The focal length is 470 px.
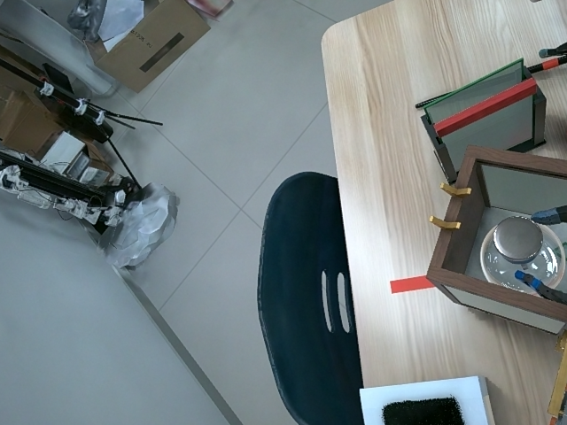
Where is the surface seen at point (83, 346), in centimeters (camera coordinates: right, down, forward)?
(-55.9, 37.6, 134.0)

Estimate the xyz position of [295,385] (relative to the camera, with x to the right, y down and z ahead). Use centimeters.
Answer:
(1.8, 25.8, 70.2)

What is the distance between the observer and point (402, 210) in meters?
0.762

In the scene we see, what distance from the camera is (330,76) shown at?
0.903 metres

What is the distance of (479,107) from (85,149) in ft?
6.010

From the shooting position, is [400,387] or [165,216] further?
[165,216]

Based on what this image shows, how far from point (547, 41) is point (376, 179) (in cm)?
34.3

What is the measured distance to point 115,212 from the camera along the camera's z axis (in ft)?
6.323

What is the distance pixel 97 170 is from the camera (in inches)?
80.16

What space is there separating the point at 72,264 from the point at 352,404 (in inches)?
50.92

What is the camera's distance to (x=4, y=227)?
1.603 meters

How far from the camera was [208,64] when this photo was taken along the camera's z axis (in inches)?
82.92

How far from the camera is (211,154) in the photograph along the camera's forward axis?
194.5 centimetres

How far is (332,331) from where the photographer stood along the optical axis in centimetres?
82.5

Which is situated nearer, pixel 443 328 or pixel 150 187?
pixel 443 328

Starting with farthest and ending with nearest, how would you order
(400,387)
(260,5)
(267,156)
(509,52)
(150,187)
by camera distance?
(260,5), (150,187), (267,156), (509,52), (400,387)

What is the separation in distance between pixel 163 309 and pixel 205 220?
0.374 m

